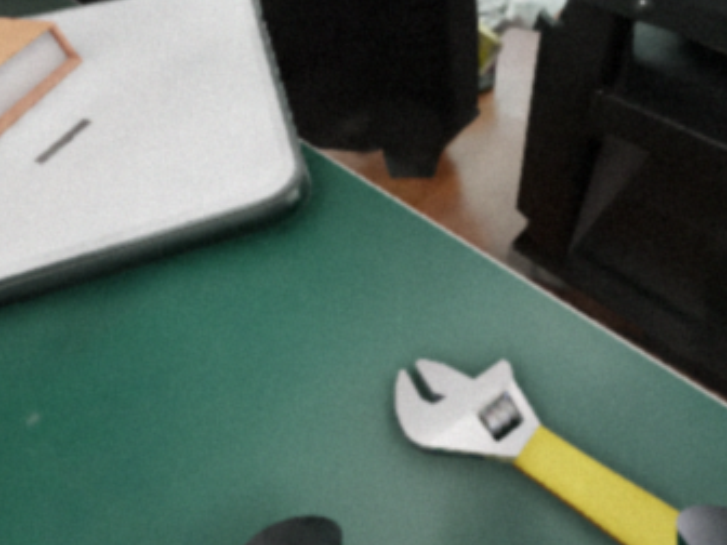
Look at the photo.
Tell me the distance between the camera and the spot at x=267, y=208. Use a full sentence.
Relative to the camera, the spot at x=267, y=208 sits at a depth of 28.1 cm.
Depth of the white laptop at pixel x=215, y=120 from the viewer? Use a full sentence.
The distance from the camera to the white laptop at pixel x=215, y=120 is 32.6 cm.
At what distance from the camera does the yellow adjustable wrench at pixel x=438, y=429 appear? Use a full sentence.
The yellow adjustable wrench at pixel x=438, y=429 has a depth from the camera of 20.9 cm.
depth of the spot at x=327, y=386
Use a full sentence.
The range from the camera to the spot at x=327, y=386 is 24.2 cm.
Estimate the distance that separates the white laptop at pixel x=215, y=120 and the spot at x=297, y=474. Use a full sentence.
From the white laptop at pixel x=215, y=120 to the spot at x=297, y=474 it is 21.8 cm.
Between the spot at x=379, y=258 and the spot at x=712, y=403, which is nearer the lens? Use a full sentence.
In the depth comparison of the spot at x=712, y=403 and the spot at x=379, y=258, the closer one is the spot at x=712, y=403.
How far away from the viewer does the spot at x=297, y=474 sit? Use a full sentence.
Along the camera's viewing axis, the spot at x=297, y=474 is 22.4 cm out.
